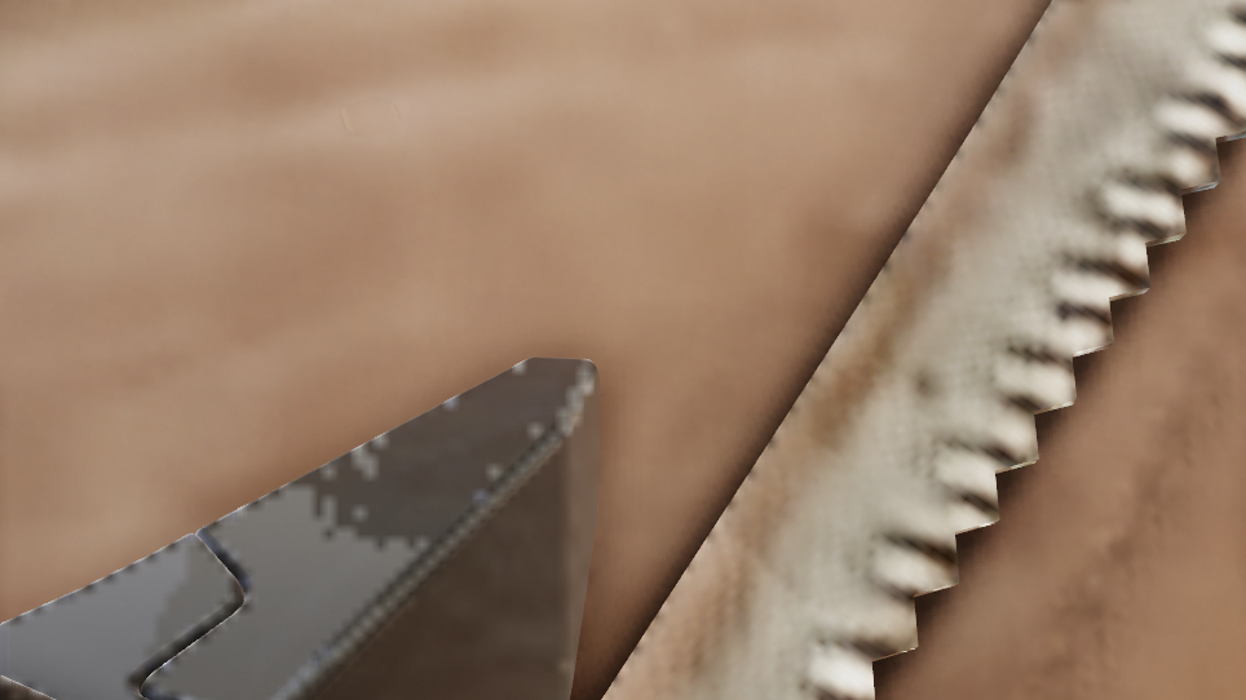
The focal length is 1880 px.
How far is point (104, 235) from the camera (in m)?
0.141
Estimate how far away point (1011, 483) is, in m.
0.144
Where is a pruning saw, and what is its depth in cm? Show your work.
Pixel: (1095, 175)
Endpoints: (1000, 84), (1182, 206)
Span in pixels = √((1182 − 1000)² + (206 − 84)²) = 219 px
True span ≈ 1.7 cm
Depth = focal length × true span / span in pixels = 1880 × 1.7 / 219 = 14.6 cm
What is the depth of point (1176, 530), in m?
0.145
